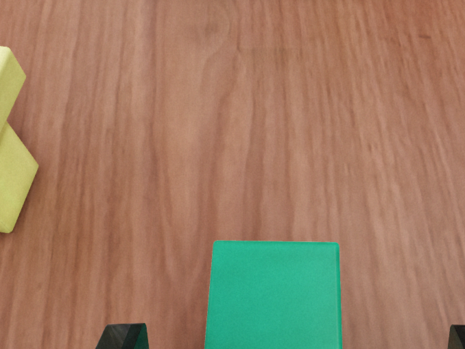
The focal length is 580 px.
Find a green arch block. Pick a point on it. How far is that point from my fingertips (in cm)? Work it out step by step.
Where the fingertips would meet: at (297, 346), depth: about 11.8 cm
Green arch block: at (284, 343), depth: about 12.0 cm
Ahead = object depth - fingertip depth = 12.0 - 11.8 = 0.2 cm
Right of the fingertips: about -0.3 cm
Down from the fingertips: about 0.0 cm
Straight-line distance = sqrt(ahead^2 + right^2 + down^2) = sqrt(0.2^2 + (-0.3)^2 + 0.0^2) = 0.4 cm
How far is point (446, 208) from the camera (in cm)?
20.5
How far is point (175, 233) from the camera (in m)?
0.20
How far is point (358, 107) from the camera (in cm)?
22.7
